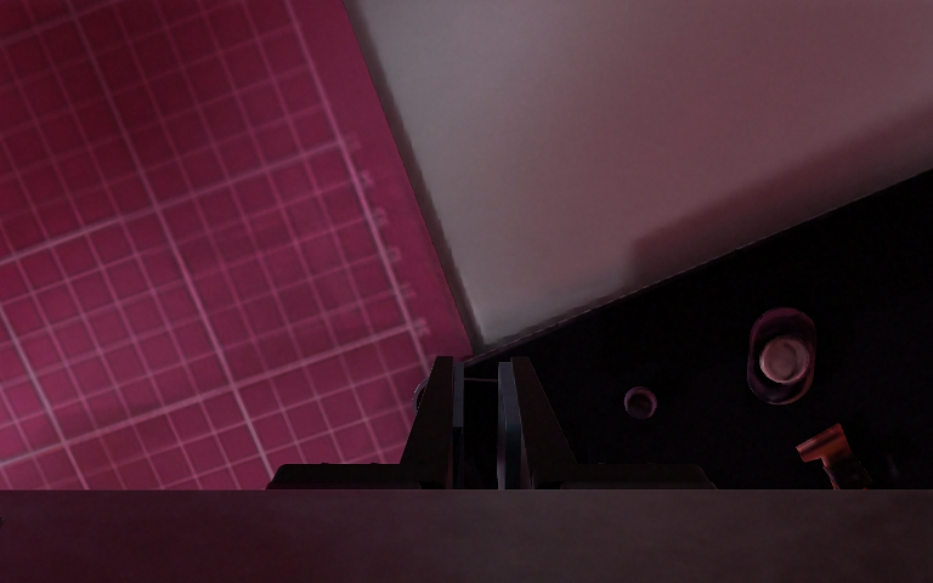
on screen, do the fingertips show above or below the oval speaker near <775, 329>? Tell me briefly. The fingertips appear below the oval speaker near <775, 329> in the camera image.
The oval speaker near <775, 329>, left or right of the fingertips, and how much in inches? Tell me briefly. Approximately 2.9 inches right.
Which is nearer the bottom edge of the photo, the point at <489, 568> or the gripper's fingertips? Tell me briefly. The point at <489, 568> is nearer the bottom of the photo than the gripper's fingertips.
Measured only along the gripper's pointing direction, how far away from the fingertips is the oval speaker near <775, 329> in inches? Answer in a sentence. I'd say 0.6 inches.
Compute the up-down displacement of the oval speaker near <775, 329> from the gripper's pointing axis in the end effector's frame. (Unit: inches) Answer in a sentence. You need 0.7 inches up.
